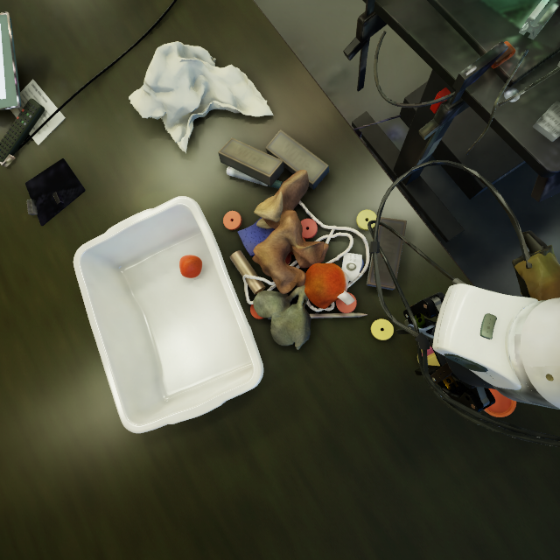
Give an estimate of the distance between the white plastic tub at [206, 353] and the white cloth at [178, 101]. I need it in centimeters.
Answer:
51.6
is pixel [451, 492] behind the white cloth at [178, 101] depth-wise
Answer:
no
Compute the depth of the dark grey block at [263, 162] in camera coordinates. I need it in centimeters.
Answer:
62.0
What's the range from the camera to the white plastic tub at [206, 353]? I need it in centimeters.
Answer:
63.8
Tell me the distance from the camera to pixel [521, 194]. I need it in centimeters.
Answer:
124.1
From the camera, how far is the yellow disc at [375, 325]? I need it in centimeters.
Answer:
58.1
